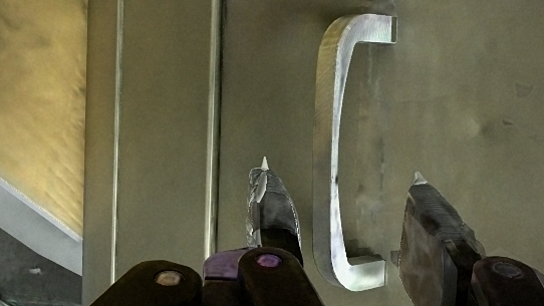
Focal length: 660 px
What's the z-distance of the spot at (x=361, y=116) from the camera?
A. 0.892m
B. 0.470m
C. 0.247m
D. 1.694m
C

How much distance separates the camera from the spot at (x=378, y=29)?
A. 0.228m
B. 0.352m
A

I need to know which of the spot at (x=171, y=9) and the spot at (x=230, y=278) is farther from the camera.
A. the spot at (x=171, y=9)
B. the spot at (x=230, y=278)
A

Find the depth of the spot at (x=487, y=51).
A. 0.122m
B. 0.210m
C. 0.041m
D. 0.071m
B

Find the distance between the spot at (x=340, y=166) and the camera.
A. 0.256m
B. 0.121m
A

